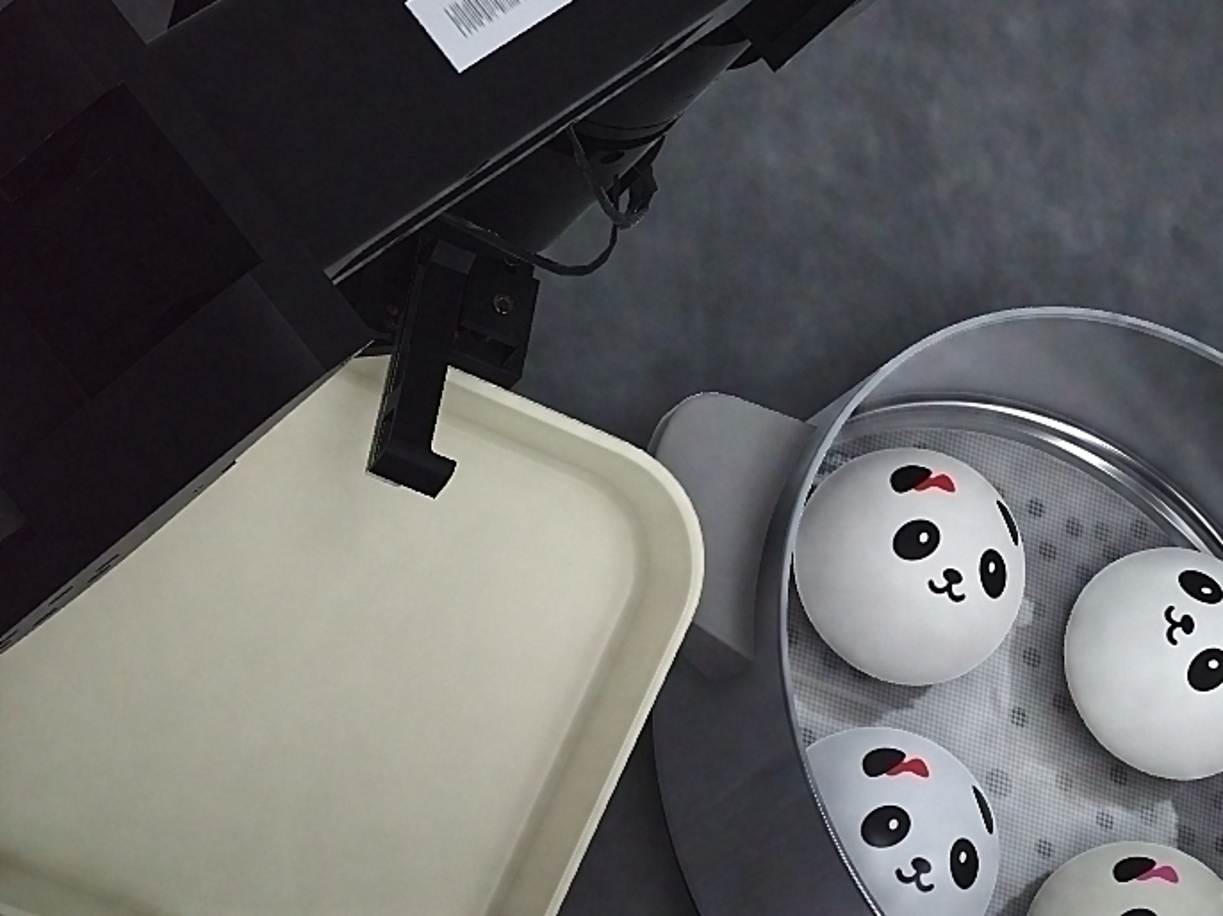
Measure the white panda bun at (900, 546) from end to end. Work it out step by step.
Physical size: about 6.9 cm
Opposite edges: (856, 458), (963, 673)
Size in pixels = sqrt((963 - 856)^2 + (673 - 458)^2) = 240 px
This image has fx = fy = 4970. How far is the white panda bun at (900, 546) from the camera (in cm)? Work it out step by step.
Depth = focal length * physical size / size in pixels = 4970 * 6.9 / 240 = 142.9 cm
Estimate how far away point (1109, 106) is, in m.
1.58
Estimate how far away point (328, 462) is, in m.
1.27
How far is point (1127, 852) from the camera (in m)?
1.43
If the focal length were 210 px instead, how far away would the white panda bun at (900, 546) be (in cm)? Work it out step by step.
Depth = focal length * physical size / size in pixels = 210 * 6.9 / 240 = 6.0 cm
